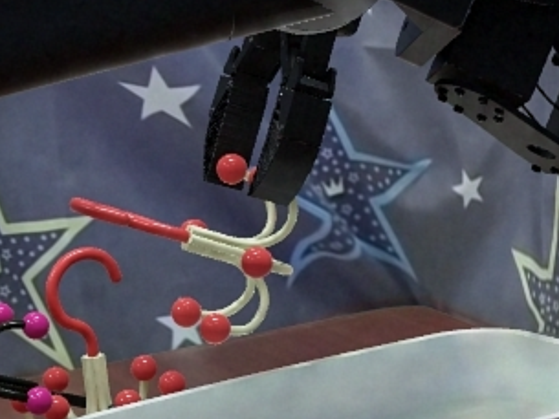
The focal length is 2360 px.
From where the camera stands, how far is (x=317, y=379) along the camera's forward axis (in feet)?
5.23

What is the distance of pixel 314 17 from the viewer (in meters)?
1.01

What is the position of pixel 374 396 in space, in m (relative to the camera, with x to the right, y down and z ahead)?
(0.065, 0.128, 1.616)

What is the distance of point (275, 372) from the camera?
158.1 cm

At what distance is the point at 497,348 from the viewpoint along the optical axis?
1.63m

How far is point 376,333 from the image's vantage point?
6.323 ft

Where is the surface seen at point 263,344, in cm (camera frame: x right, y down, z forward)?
(-1.4, 11.1, 193.4)

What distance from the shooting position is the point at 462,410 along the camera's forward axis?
163.9 centimetres

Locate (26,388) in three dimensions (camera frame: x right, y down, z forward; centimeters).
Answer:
(-18.0, 12.8, 167.6)

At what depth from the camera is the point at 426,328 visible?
1.93 meters

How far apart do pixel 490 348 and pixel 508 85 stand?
657mm

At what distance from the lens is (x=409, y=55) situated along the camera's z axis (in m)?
1.01

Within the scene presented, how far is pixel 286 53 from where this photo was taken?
1.45 metres
